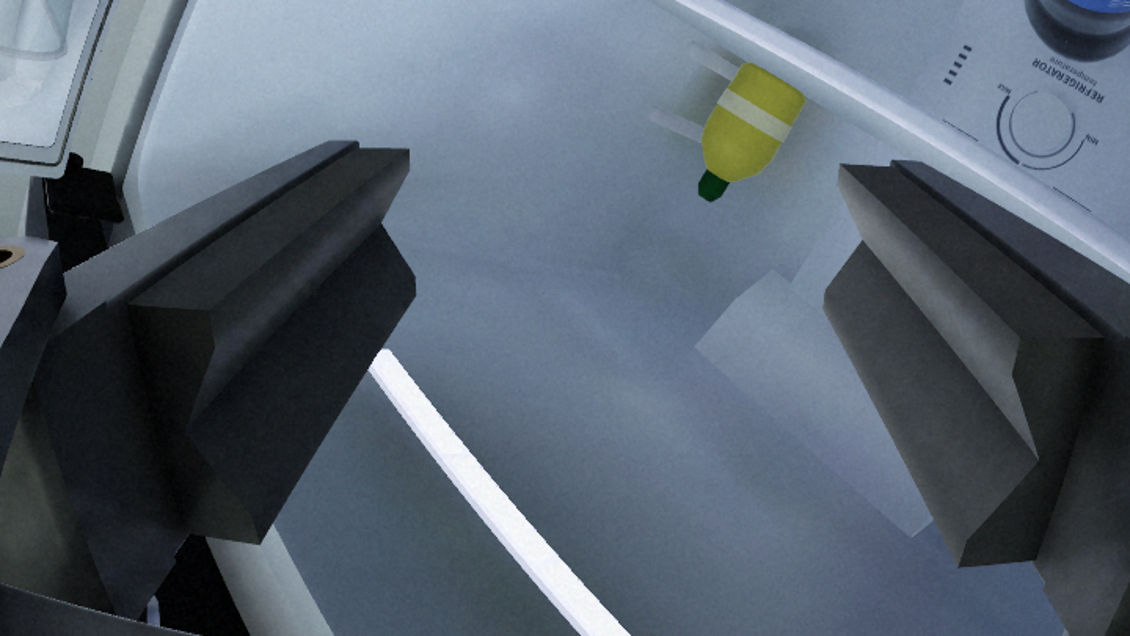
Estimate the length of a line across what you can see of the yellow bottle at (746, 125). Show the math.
Actual size: about 5.3 cm
Endpoints: (715, 108), (780, 145)
Size in the image = sqrt((780 - 715)^2 + (145 - 108)^2) = 75 px
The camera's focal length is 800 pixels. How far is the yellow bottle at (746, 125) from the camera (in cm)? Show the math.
Depth = focal length * actual size / size in the image = 800 * 5.3 / 75 = 56.5 cm
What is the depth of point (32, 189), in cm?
33.6
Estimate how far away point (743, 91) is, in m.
0.551
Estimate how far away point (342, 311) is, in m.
0.086
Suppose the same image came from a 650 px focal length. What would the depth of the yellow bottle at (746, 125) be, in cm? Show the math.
Depth = focal length * actual size / size in the image = 650 * 5.3 / 75 = 45.9 cm
